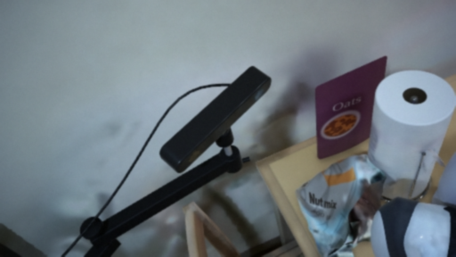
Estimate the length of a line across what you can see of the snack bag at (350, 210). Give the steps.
Actual span ≈ 18.2 cm
Endpoints: (331, 165), (363, 240)
Apparent span = √((363 − 331)² + (240 − 165)²) = 82 px
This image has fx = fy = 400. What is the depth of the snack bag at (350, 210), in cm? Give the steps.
Depth = focal length × actual span / apparent span = 400 × 18.2 / 82 = 88.8 cm
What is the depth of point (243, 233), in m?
1.522
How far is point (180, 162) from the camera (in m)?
0.464
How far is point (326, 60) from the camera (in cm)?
101.4
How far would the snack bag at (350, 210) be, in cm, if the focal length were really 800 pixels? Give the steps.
Depth = focal length × actual span / apparent span = 800 × 18.2 / 82 = 177.6 cm
